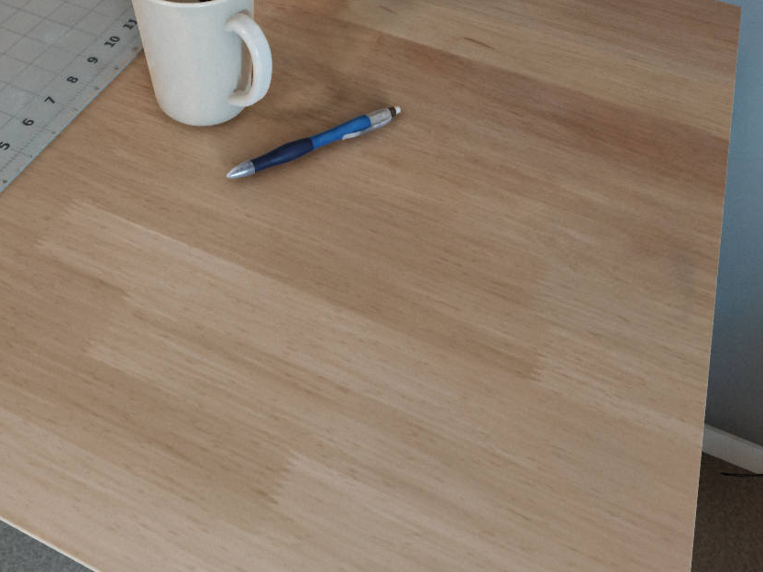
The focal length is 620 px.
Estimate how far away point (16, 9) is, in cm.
49.7
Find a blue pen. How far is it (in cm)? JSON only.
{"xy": [290, 153], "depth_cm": 41.1}
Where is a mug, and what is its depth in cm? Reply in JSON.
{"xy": [194, 57], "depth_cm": 38.1}
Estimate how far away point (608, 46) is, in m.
0.506
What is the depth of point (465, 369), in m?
0.341
